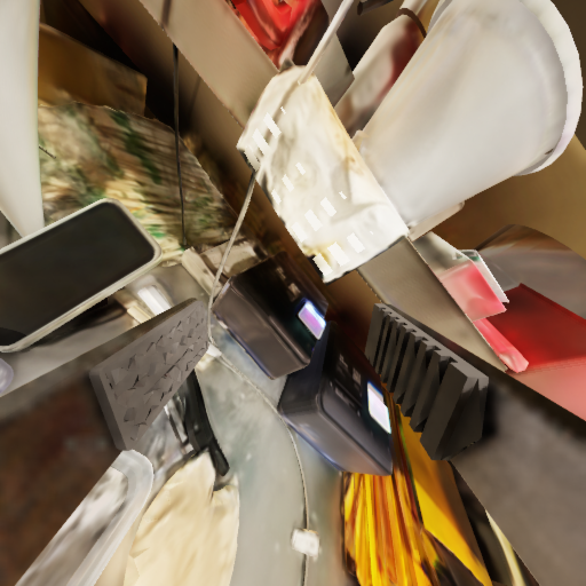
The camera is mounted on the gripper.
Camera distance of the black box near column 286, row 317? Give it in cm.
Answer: 27 cm
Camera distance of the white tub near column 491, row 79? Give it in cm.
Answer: 8 cm
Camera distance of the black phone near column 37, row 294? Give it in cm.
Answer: 15 cm
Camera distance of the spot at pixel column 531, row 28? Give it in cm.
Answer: 7 cm
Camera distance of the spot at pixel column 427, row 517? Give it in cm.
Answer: 23 cm
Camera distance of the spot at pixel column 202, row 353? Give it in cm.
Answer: 7 cm
